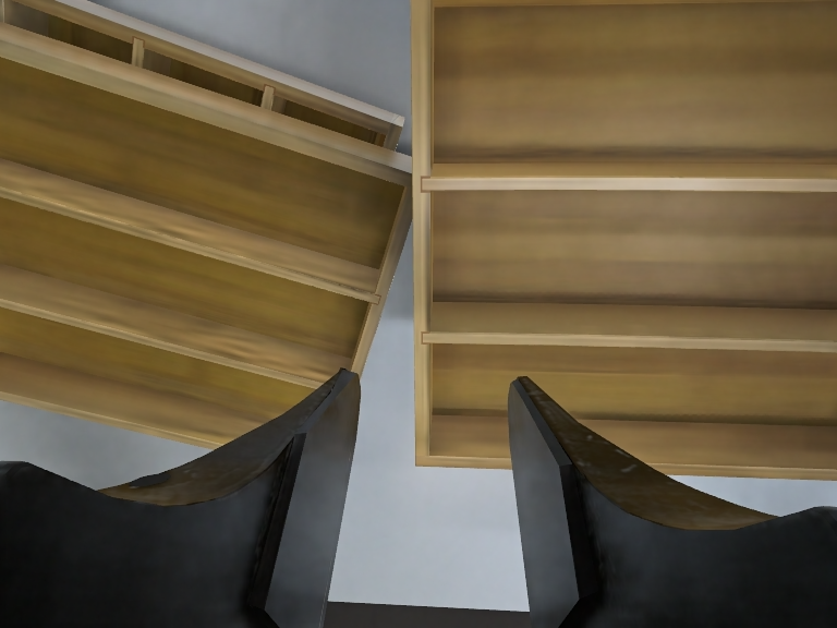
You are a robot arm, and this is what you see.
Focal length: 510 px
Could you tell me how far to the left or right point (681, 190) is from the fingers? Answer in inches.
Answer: Right by 3.7 inches
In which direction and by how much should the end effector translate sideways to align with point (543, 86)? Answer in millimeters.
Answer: Right by 43 millimeters
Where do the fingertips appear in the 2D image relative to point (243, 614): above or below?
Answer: Above
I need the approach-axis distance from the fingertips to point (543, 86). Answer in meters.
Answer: 0.134 meters
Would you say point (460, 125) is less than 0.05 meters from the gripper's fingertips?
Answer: No
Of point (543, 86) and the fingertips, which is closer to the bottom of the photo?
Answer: The fingertips
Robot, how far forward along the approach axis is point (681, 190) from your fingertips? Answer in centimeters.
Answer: 8.8 centimeters
